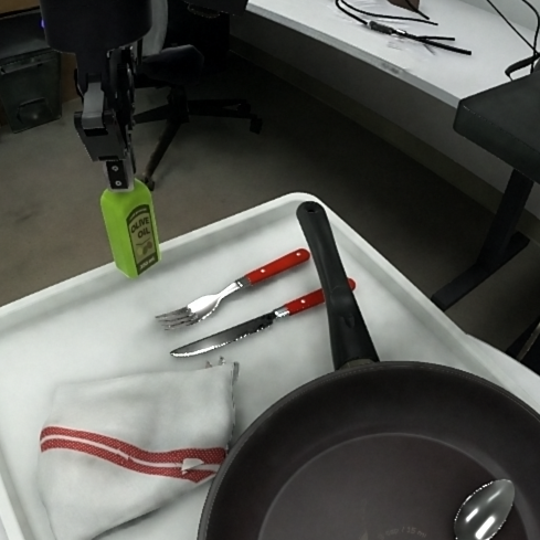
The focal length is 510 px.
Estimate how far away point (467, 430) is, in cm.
39.9
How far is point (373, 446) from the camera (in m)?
0.403
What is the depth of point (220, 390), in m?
0.391
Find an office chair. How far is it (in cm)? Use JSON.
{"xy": [171, 69], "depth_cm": 172.3}
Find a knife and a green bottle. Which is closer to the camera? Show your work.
Knife: pixel (313, 297), depth ≈ 52.3 cm
Green bottle: pixel (127, 228), depth ≈ 42.2 cm
Compare the depths: 42.2 < 52.3
Closer to the camera: green bottle
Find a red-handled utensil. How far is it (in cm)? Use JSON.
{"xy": [477, 531], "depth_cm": 33.5}
